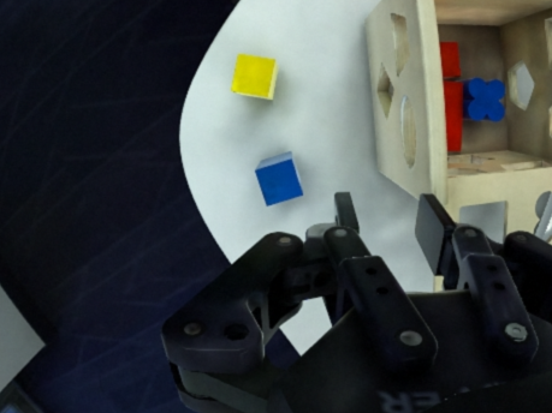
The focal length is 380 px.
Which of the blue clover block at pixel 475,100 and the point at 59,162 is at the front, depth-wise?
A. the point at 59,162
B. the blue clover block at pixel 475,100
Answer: B
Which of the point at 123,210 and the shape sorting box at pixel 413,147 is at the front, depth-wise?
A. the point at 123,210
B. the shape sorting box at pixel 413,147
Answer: B
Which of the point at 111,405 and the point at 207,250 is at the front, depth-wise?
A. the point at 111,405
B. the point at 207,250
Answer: B
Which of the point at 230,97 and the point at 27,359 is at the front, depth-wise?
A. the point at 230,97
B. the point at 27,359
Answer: A
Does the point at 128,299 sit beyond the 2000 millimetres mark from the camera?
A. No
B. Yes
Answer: A
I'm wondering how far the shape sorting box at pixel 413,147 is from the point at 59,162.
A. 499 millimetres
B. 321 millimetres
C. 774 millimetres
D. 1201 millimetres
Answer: D
